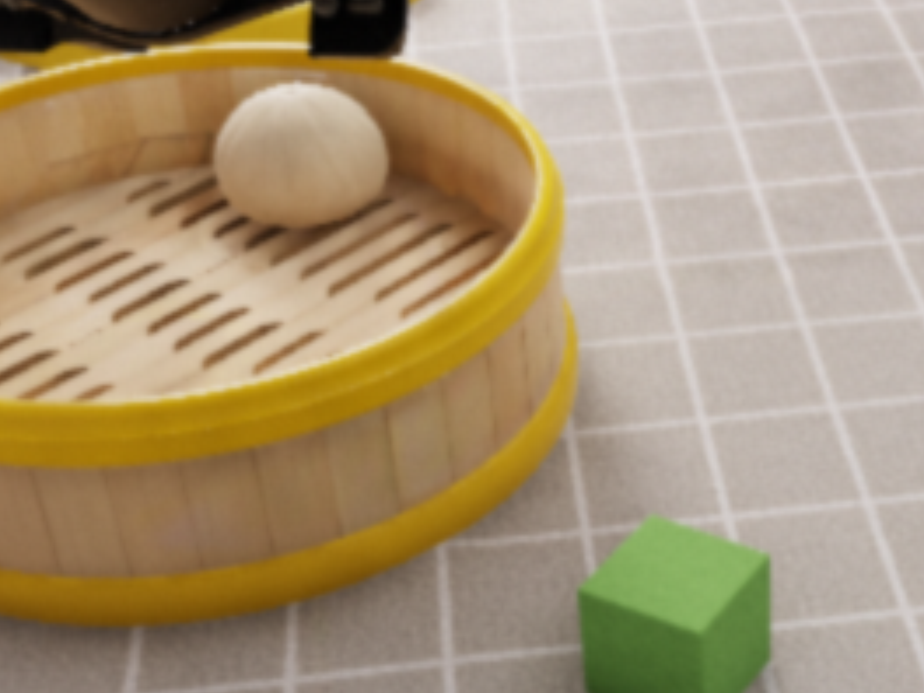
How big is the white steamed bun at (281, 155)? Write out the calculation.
True size ≈ 5.3 cm
Opposite edges: (213, 155), (387, 155)
Size in pixels = 387 - 213 = 174 px
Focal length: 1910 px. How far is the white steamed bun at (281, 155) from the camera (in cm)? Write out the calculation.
Depth = focal length × true size / size in pixels = 1910 × 5.3 / 174 = 58.2 cm
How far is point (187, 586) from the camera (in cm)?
48.6
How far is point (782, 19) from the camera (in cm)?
79.1
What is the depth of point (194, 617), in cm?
49.2
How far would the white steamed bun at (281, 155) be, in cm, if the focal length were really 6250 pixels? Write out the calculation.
Depth = focal length × true size / size in pixels = 6250 × 5.3 / 174 = 190.4 cm
